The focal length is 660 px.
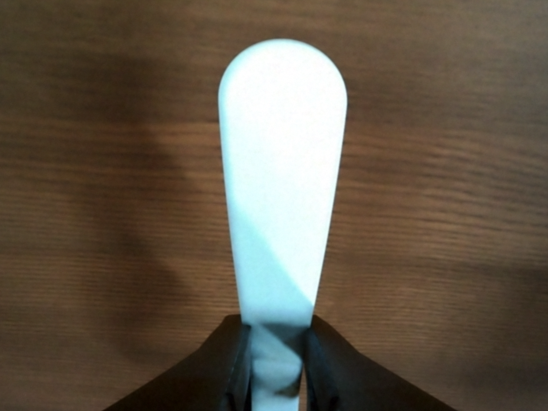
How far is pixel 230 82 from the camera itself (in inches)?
4.37

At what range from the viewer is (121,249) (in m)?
0.199

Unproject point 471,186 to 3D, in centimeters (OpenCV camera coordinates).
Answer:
(5.4, -0.5, 18.0)

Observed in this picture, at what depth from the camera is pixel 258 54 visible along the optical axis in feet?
0.353

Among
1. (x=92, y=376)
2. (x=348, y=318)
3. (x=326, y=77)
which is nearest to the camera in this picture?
(x=326, y=77)

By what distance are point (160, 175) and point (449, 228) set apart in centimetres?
8.4

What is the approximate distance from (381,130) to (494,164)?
0.033 m

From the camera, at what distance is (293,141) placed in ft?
0.380

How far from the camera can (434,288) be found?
0.687 ft

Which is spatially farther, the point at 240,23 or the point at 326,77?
the point at 240,23

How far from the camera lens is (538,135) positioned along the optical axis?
0.552ft

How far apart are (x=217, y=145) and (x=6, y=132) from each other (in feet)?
0.178

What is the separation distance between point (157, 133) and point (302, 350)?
0.217 ft

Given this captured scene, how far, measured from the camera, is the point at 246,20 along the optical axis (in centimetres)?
14.8

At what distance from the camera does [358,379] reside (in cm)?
10.9

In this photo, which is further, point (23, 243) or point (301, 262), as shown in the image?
point (23, 243)

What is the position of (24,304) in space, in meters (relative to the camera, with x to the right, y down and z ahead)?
(-0.082, 0.033, 0.218)

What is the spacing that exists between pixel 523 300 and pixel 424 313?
0.104ft

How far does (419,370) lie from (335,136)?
150 millimetres

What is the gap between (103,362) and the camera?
240mm

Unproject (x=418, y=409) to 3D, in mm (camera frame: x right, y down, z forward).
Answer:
(21, 29, 95)

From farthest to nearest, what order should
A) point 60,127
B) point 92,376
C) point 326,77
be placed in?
point 92,376, point 60,127, point 326,77

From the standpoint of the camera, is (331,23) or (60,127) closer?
(331,23)
